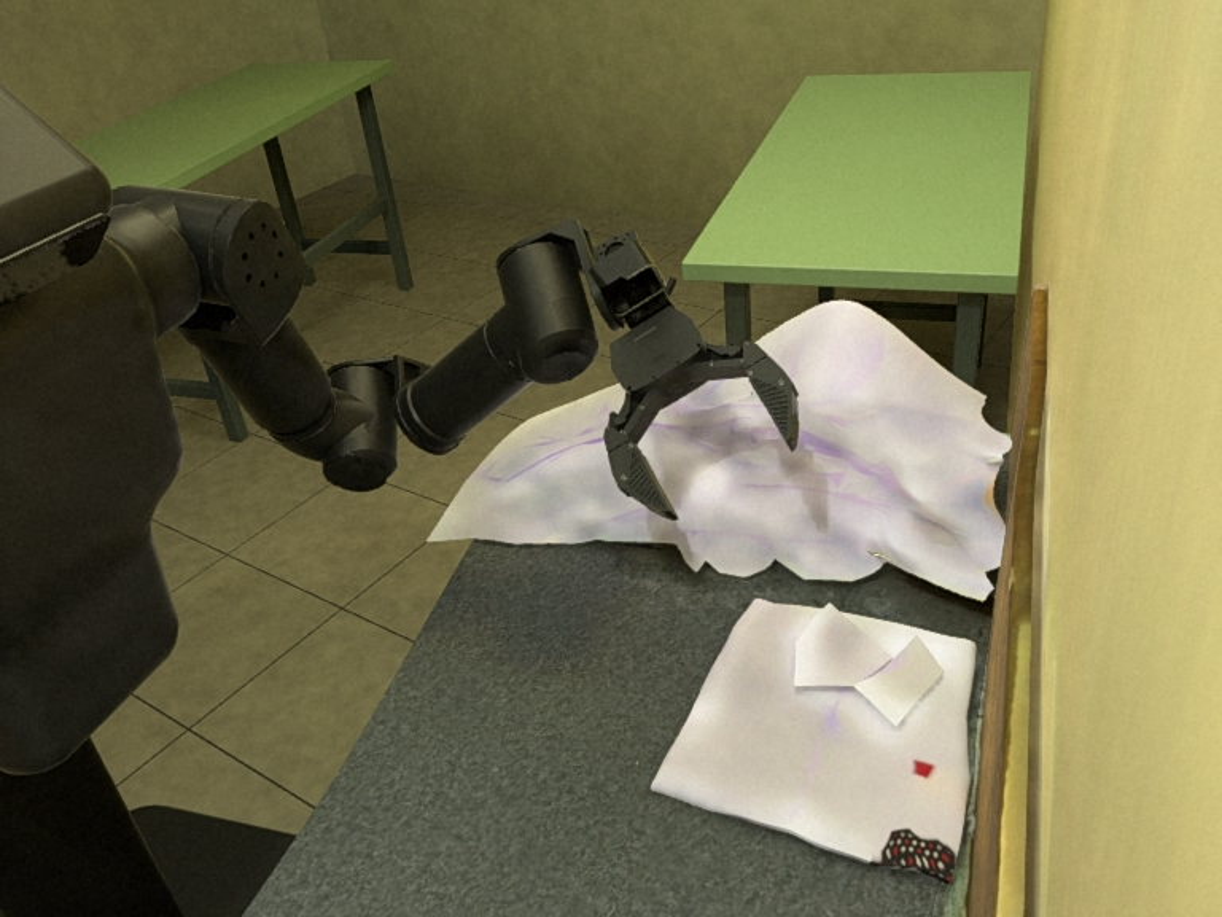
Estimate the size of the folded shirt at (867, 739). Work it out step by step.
Actual size ≈ 23.4 cm
Edges: (698, 695), (968, 765)
Apparent size = √((968 − 698)² + (765 − 695)²) = 279 px
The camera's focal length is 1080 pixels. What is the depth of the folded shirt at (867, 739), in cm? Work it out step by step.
Distance = focal length × actual size ÷ apparent size = 1080 × 23.4 ÷ 279 = 90.6 cm
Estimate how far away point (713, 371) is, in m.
0.918
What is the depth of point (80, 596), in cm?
77.1
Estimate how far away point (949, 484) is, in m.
1.064
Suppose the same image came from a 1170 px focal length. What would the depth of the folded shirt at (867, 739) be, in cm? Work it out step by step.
Distance = focal length × actual size ÷ apparent size = 1170 × 23.4 ÷ 279 = 98.1 cm
